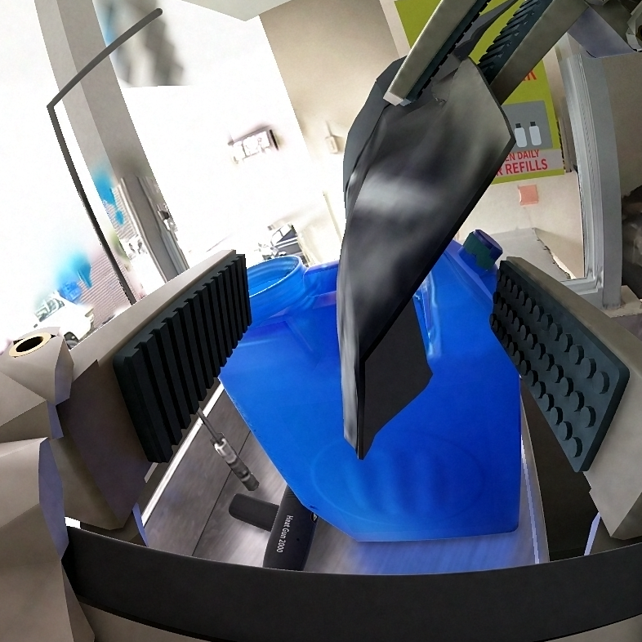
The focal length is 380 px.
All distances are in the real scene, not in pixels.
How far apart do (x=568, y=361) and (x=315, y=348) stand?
30.3 cm

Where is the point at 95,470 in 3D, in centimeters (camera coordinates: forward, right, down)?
(4.0, -2.9, 1.8)

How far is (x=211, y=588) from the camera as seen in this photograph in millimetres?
17

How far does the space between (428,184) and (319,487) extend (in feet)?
1.500

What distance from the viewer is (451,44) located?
7.3 centimetres

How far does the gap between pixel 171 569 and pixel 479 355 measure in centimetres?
31.7

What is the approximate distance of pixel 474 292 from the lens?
297 mm

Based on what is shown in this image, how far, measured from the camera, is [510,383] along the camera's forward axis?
30.7cm

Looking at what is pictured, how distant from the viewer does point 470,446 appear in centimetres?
35.7

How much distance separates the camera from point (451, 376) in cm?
31.8

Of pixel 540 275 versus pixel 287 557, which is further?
pixel 287 557

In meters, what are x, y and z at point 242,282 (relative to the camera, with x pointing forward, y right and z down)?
(0.094, -0.020, -0.010)

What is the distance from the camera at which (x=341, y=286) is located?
8.1cm

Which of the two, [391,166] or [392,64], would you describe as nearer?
[391,166]

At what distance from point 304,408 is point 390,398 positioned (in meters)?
0.297

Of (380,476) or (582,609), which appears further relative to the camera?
(380,476)

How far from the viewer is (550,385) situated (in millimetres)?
58
